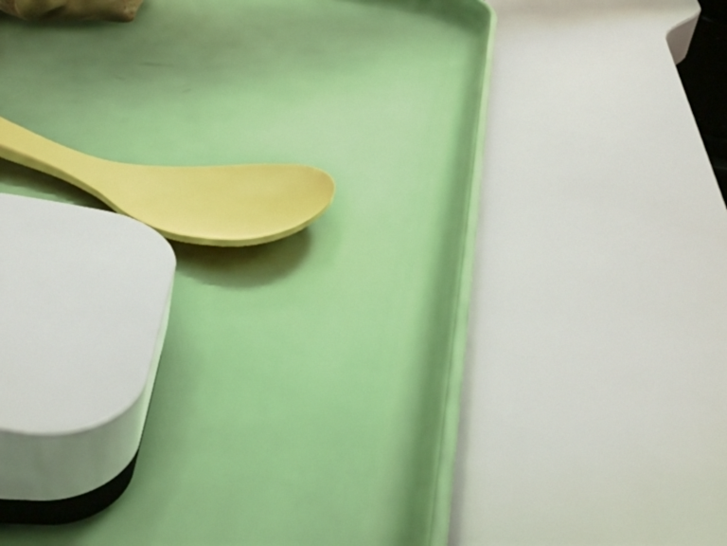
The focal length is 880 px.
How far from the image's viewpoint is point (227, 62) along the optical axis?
303 millimetres

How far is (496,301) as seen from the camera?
0.214 meters

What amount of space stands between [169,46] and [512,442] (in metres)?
0.201

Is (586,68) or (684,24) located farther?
(684,24)

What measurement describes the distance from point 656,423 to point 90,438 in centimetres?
11.6

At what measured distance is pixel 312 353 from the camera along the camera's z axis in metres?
0.182

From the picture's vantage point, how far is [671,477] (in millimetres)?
172

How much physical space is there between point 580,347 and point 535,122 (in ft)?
0.404

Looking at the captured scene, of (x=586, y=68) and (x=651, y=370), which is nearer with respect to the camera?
(x=651, y=370)

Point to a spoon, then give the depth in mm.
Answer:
(242, 217), 214 mm

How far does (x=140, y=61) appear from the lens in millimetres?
296

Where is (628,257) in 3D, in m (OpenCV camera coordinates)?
(0.072, -0.004, 0.237)

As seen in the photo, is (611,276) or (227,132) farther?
(227,132)

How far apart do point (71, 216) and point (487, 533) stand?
0.097 meters

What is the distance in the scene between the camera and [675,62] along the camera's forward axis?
43.7cm

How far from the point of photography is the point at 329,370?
0.584 ft

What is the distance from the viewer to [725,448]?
18.0 centimetres

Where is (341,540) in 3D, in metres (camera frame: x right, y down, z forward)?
(-0.004, 0.044, 0.144)
